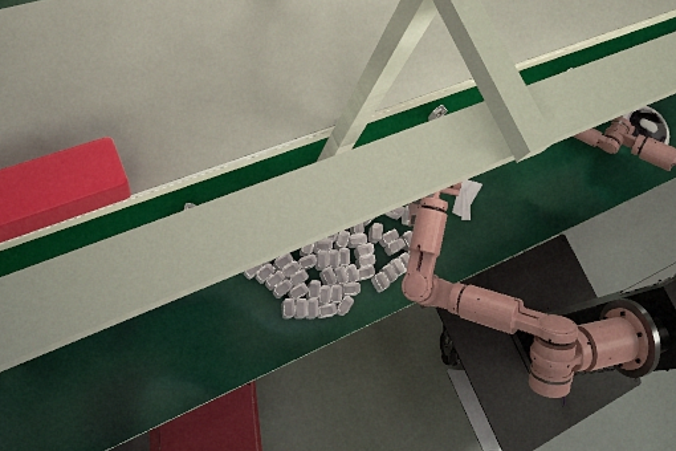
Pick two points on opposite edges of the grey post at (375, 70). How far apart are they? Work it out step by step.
Real size ≈ 5.7 cm
Edge pixels: (365, 65), (394, 79)
Apparent size = √((394 − 365)² + (79 − 65)²) = 32 px
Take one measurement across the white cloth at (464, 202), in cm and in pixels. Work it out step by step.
Real size ≈ 11.0 cm
Edge pixels: (460, 215), (472, 181)
Apparent size = √((472 − 460)² + (215 − 181)²) = 36 px
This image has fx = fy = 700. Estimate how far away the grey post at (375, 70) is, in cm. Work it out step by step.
Distance = focal length × real size / apparent size = 700 × 5.7 / 32 = 124.7 cm
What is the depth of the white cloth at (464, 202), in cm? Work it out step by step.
Distance = focal length × real size / apparent size = 700 × 11.0 / 36 = 213.9 cm
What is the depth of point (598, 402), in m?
2.35
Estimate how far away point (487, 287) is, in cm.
239.1
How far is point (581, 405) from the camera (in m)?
2.33
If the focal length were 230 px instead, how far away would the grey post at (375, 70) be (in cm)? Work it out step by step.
Distance = focal length × real size / apparent size = 230 × 5.7 / 32 = 41.0 cm
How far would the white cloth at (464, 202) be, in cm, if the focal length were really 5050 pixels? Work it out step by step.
Distance = focal length × real size / apparent size = 5050 × 11.0 / 36 = 1543.1 cm
